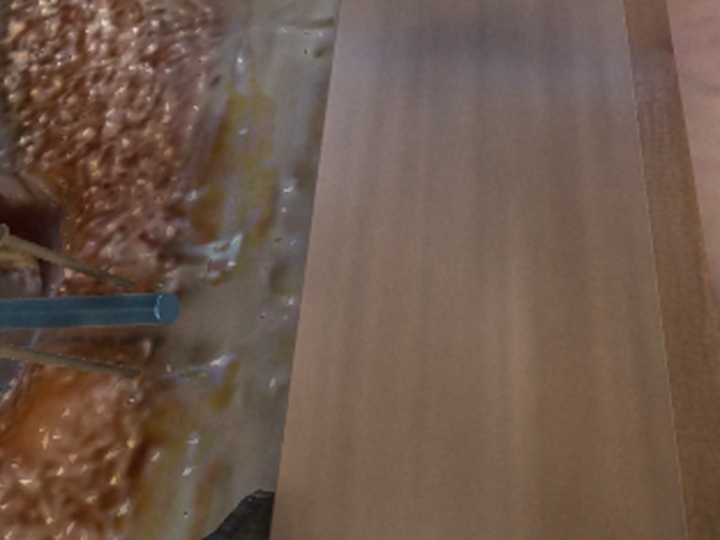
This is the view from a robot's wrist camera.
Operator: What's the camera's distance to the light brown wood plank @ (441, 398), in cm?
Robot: Maybe 10 cm.
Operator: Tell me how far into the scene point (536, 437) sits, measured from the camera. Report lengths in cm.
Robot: Around 9 cm.
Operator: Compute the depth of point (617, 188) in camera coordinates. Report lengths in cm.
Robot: It's about 10 cm away.
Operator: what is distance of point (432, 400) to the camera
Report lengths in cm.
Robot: About 10 cm from the camera.
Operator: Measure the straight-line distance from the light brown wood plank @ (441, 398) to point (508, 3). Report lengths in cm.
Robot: 9 cm
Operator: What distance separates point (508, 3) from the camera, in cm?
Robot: The depth is 12 cm.
